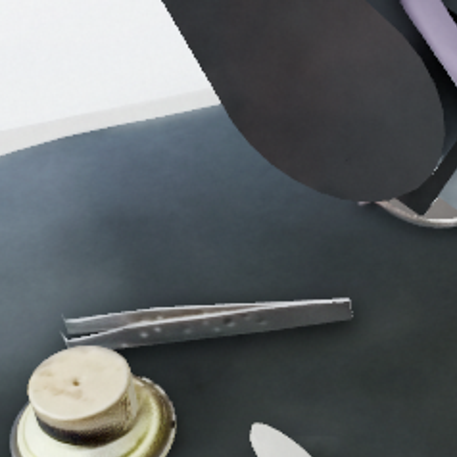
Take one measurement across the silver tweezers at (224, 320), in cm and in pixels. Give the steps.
True size ~ 11.8 cm
Edges: (61, 334), (351, 310)
Size in pixels = sqrt((351 - 61)**2 + (334 - 310)**2) = 291 px
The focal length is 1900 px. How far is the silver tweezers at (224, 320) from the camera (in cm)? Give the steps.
Distance = focal length * true size / size in pixels = 1900 * 11.8 / 291 = 77.0 cm
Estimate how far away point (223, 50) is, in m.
0.45
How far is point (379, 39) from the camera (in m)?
0.42
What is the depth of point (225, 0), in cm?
43.7
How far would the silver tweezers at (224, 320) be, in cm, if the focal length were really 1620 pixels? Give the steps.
Distance = focal length * true size / size in pixels = 1620 * 11.8 / 291 = 65.7 cm
